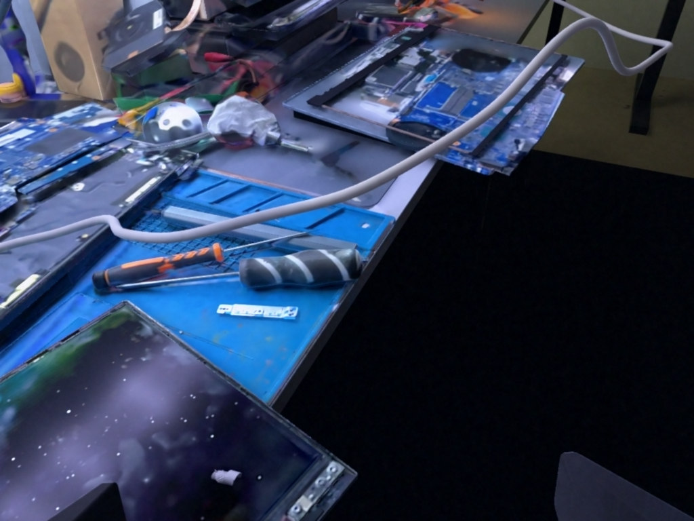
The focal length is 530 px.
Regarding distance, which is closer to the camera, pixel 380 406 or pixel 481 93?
pixel 481 93

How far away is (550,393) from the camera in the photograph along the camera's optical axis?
4.035ft

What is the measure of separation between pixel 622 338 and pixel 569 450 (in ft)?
1.279

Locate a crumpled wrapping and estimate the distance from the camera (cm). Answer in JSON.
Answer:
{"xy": [238, 112], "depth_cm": 56.8}

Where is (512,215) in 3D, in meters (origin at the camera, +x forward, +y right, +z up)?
(1.785, 0.561, 0.153)

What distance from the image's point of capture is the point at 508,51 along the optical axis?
0.740 meters

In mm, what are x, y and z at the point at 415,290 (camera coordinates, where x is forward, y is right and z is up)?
(1302, 170, -73)

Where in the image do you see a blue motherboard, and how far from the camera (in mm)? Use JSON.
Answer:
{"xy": [52, 135], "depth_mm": 543}

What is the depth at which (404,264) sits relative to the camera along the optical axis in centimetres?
160.2

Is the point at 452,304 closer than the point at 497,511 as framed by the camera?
No

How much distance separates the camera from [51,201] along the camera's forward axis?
46.2 centimetres

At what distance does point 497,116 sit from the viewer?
0.589 metres

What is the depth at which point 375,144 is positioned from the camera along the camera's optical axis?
57.7 centimetres

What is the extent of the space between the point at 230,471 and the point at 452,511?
0.885 meters

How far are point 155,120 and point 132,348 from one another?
0.305m

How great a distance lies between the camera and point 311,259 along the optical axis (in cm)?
38.4

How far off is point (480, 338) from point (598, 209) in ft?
2.527

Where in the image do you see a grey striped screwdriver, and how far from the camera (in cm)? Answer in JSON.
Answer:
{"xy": [282, 273], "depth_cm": 38.6}

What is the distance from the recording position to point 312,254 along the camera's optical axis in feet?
1.270

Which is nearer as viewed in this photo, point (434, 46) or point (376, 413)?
point (434, 46)
